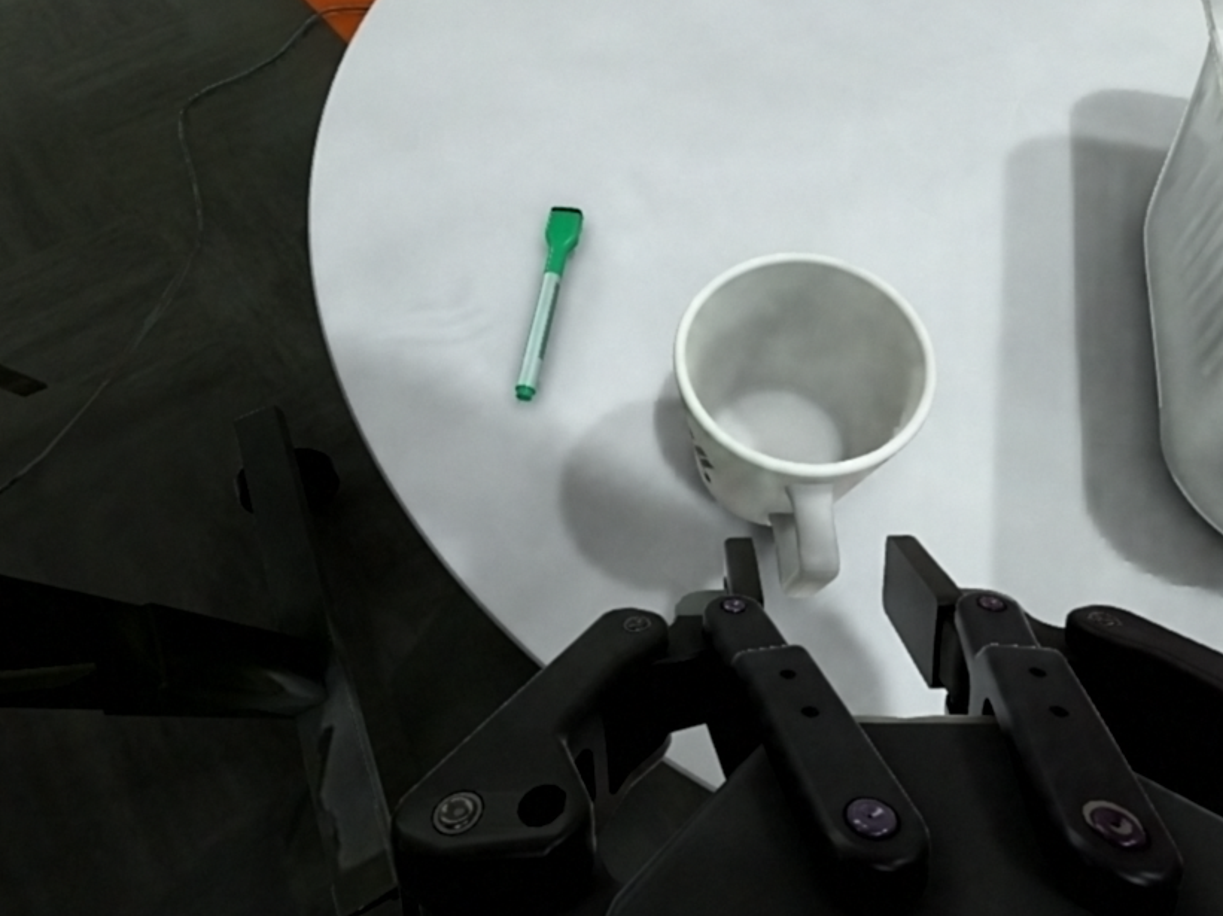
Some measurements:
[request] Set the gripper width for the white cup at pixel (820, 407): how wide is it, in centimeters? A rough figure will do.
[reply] I'd put it at 8 centimeters.
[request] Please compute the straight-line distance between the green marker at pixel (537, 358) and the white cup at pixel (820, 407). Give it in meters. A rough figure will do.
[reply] About 0.14 meters.
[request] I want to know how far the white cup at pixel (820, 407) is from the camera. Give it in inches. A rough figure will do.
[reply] Somewhere near 12 inches.
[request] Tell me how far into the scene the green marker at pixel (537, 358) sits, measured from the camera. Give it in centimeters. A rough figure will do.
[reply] Depth: 32 centimeters.
